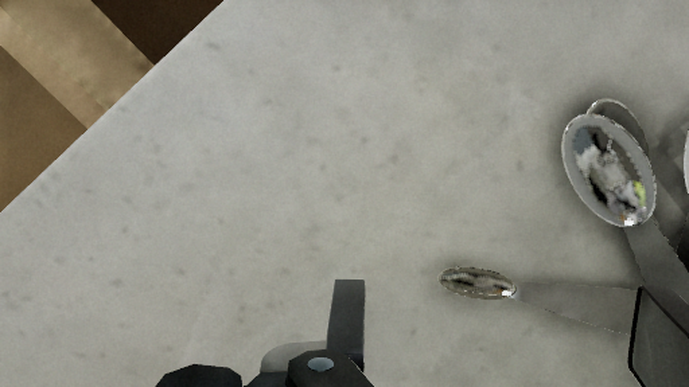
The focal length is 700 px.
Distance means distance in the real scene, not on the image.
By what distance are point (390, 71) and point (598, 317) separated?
11.9 centimetres

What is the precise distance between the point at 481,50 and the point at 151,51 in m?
0.977

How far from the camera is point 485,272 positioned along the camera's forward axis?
0.256 meters

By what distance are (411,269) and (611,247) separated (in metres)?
0.074

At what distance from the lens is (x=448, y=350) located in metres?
0.268

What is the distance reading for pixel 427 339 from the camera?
0.266 metres

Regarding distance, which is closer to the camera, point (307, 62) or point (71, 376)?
point (307, 62)

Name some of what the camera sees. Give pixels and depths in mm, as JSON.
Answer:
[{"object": "steel measuring spoons", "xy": [621, 155], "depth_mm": 238}]

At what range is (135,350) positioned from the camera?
0.867 feet

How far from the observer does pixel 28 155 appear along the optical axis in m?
0.413

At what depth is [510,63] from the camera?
0.234 m

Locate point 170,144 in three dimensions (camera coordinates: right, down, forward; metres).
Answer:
(-0.060, -0.017, 0.240)

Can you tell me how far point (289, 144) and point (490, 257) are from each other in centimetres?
8.4

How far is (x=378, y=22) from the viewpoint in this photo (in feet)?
0.751

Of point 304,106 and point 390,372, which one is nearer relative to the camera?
point 304,106

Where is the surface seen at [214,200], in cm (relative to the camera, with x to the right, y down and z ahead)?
(-4.6, 0.3, 24.7)

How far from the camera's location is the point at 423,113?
23.9 cm

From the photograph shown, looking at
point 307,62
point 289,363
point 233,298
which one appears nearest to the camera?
point 289,363
